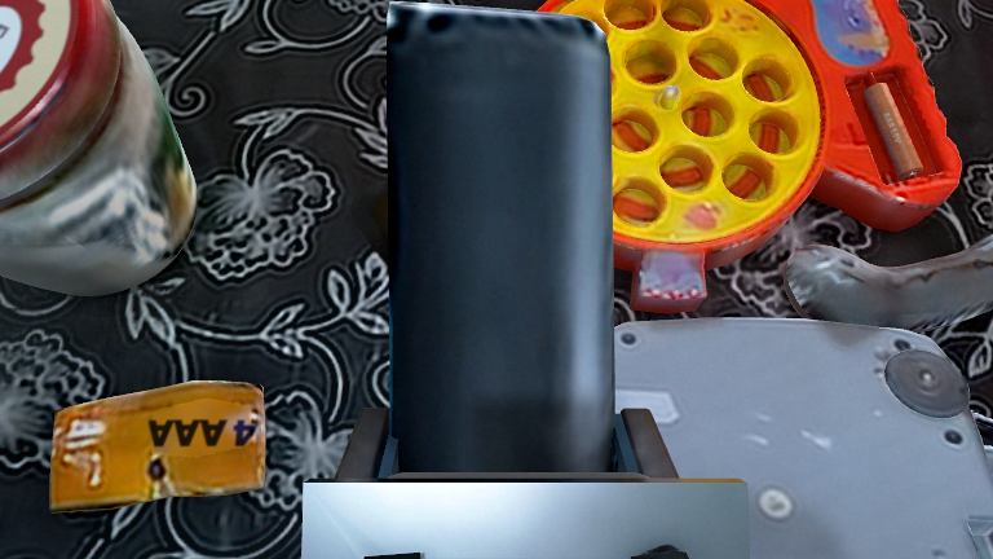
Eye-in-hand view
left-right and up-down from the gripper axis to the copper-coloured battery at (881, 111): Right 165 mm and up 42 mm
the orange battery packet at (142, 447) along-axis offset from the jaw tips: 145 mm
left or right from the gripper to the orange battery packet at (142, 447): Left
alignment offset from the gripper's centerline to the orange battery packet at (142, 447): Left 142 mm and down 81 mm
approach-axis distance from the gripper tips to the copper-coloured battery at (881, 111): 217 mm
